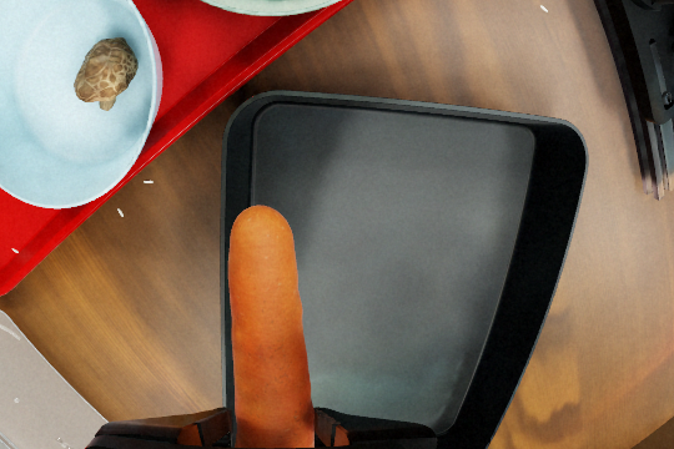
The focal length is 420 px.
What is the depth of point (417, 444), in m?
0.077
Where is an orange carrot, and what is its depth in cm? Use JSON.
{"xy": [261, 372], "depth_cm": 11.1}
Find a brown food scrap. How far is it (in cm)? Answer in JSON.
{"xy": [91, 80], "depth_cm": 18.8}
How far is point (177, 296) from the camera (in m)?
0.257
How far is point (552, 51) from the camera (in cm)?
21.0
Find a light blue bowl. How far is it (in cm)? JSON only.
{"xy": [61, 140], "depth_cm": 22.5}
